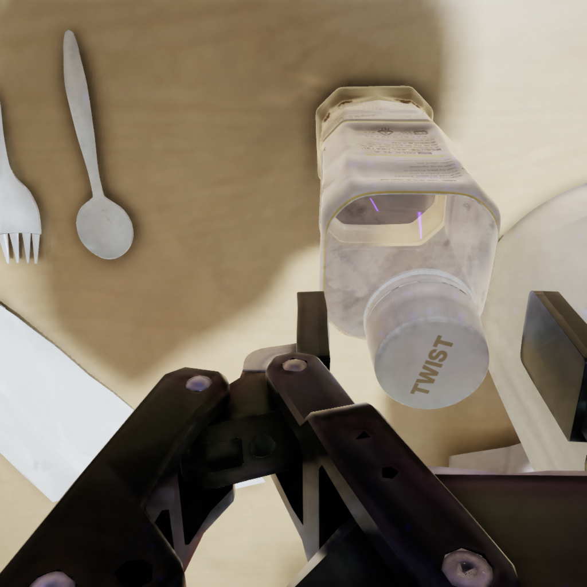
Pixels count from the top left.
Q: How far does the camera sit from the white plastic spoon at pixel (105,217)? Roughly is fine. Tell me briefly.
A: It's roughly 37 cm from the lens.
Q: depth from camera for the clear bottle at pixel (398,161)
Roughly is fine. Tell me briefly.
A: Roughly 22 cm.
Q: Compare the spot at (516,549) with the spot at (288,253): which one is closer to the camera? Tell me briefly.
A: The spot at (516,549) is nearer.
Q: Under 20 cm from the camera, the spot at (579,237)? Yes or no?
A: No.
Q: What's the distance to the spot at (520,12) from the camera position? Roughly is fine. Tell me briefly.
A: That's 31 cm.
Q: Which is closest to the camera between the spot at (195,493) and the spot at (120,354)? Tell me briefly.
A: Looks like the spot at (195,493).
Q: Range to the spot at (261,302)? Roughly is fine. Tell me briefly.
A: Somewhere near 40 cm.
